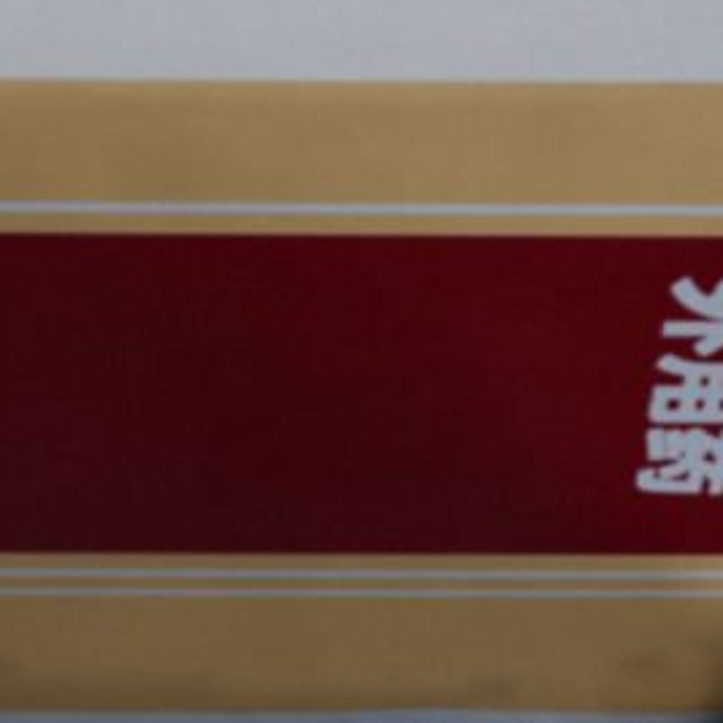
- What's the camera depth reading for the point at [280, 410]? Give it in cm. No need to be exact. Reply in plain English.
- Approximately 9 centimeters.
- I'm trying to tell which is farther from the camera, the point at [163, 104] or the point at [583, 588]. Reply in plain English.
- The point at [583, 588] is the farther one.
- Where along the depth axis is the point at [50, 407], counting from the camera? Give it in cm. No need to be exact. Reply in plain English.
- It's roughly 9 centimeters from the lens.
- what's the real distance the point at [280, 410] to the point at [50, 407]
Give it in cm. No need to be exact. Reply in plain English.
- My estimate is 1 centimeter.
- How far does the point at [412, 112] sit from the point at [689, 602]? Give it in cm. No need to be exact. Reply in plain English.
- That's roughly 4 centimeters.
